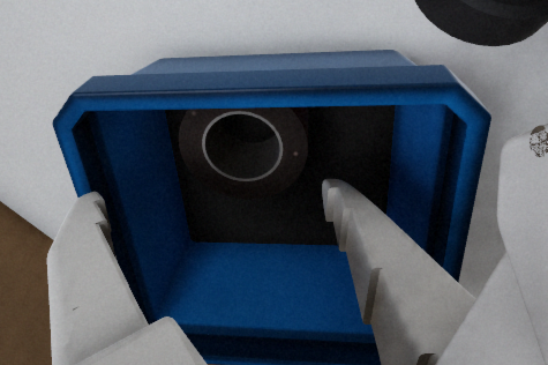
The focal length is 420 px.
Calculate the tool-frame translation, excluding approach, that aligns the gripper with the surface at (229, 15). I need it in centimetres. Format: JSON Use signs: + is right and up. -> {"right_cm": -1.3, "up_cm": 3.6}
Which way, and how far, should the hand shift sideways to be centered on the surface at (249, 186)? I need it in centimetres. Format: JSON Use signs: + is right. -> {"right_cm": -0.5}
How big a vertical shift, in the gripper frame, aims the gripper at the surface at (249, 186)? I need it in centimetres. Format: JSON Use signs: + is up. -> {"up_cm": -1.8}
Tell me the along-axis distance from the gripper's tips to the surface at (249, 186). I need it in centimetres. Format: JSON -> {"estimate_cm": 2.3}
Looking down the gripper's axis, how far ahead of the tips is the surface at (229, 15)? I need it in centimetres. Format: JSON -> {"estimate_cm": 5.2}
